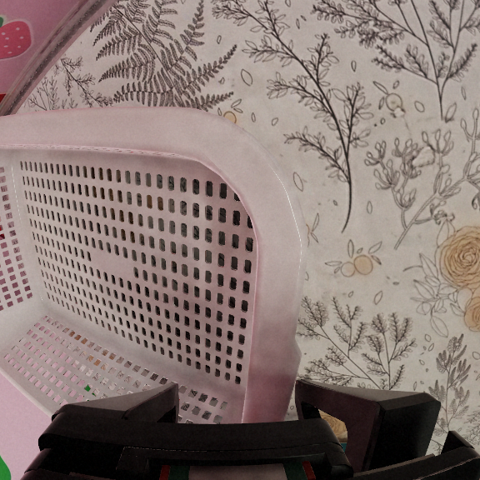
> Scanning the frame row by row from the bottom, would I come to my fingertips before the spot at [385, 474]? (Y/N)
N.
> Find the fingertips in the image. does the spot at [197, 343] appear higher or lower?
The spot at [197, 343] is higher in the image.
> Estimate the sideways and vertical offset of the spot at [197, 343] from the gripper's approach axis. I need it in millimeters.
The gripper should go 26 mm left and 17 mm down.
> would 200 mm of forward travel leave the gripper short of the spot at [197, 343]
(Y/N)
N
